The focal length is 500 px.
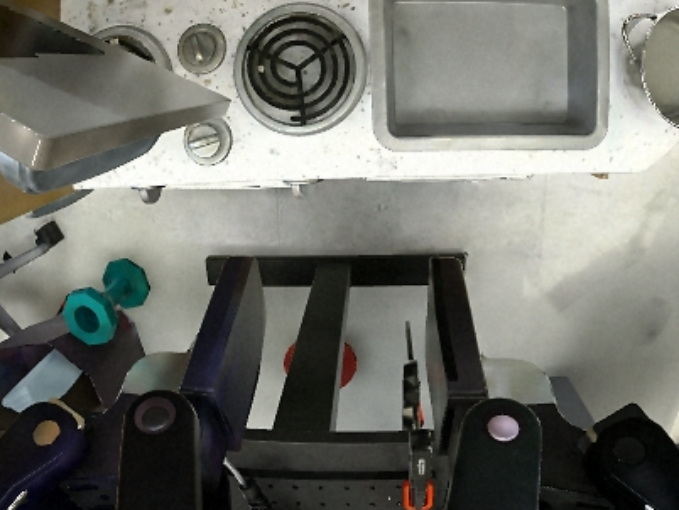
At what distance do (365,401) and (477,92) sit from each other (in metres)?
0.945

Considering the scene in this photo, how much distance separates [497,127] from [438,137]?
0.285ft

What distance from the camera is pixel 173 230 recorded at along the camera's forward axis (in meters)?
1.146

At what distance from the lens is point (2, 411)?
0.851 metres

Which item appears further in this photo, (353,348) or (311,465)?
(353,348)

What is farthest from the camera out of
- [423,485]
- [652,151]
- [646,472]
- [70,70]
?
[652,151]

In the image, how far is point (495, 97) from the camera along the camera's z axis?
52.6cm

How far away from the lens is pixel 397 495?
1.493 feet

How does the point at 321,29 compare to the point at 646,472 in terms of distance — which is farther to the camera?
the point at 321,29

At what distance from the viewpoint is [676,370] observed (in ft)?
3.951

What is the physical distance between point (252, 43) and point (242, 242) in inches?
28.48

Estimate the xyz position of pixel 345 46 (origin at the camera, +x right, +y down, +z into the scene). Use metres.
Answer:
(0.004, -0.197, 0.442)

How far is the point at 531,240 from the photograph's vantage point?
1097 millimetres

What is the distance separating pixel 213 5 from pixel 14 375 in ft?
3.899

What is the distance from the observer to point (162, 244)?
3.807 feet

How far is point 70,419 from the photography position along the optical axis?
6.9 centimetres

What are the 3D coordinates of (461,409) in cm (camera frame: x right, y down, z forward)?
(1.9, 2.5, 7.5)
